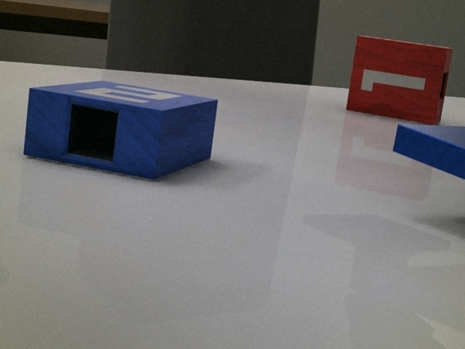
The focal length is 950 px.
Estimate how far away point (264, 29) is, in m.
0.877
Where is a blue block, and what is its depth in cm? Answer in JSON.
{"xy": [83, 131], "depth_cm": 26.9}
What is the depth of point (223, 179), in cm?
27.2
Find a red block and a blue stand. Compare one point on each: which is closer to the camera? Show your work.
Red block: pixel (418, 81), depth: about 49.3 cm
Blue stand: pixel (430, 149), depth: about 24.2 cm
Compare the depths: 24.2 < 49.3
Answer: blue stand
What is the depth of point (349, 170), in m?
0.316
